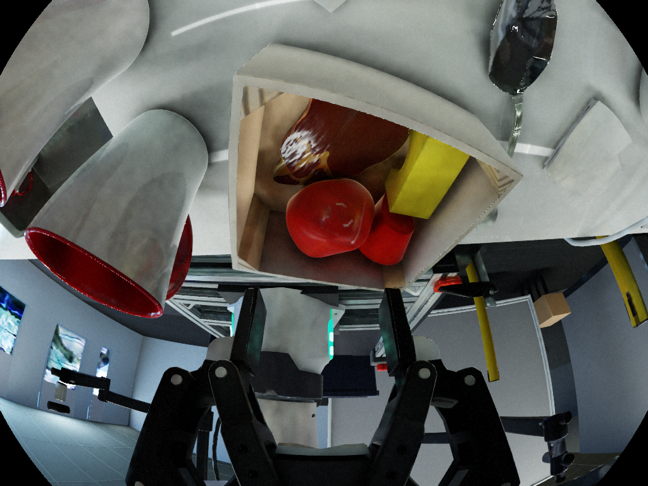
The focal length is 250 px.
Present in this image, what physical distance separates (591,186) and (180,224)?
364 mm

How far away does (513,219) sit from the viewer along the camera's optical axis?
20.5 centimetres

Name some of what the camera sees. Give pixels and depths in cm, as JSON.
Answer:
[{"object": "red white mug", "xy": [118, 238], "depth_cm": 7.5}, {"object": "white cable", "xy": [581, 243], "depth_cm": 21.8}, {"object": "white napkin", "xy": [590, 144], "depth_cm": 11.2}, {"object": "metal spoon", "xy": [520, 56], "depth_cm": 8.6}]

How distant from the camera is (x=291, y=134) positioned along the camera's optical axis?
13.4cm

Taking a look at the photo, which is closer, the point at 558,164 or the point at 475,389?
the point at 475,389

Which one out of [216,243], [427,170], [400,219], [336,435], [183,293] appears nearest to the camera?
[427,170]

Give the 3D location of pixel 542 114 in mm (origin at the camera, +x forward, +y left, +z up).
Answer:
(113, -155, 91)

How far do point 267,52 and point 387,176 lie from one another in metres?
0.12

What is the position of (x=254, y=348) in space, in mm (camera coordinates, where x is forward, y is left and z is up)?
(99, 30, -46)

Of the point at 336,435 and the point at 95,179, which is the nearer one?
the point at 95,179

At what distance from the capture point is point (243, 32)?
0.308 ft

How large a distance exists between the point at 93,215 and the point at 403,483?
5.52 inches

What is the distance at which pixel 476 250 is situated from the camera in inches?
12.67

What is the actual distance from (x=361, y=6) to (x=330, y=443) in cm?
197.1

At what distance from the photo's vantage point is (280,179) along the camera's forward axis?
162mm

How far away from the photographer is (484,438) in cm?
5.5

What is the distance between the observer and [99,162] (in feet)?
0.27

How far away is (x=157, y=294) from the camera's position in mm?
94
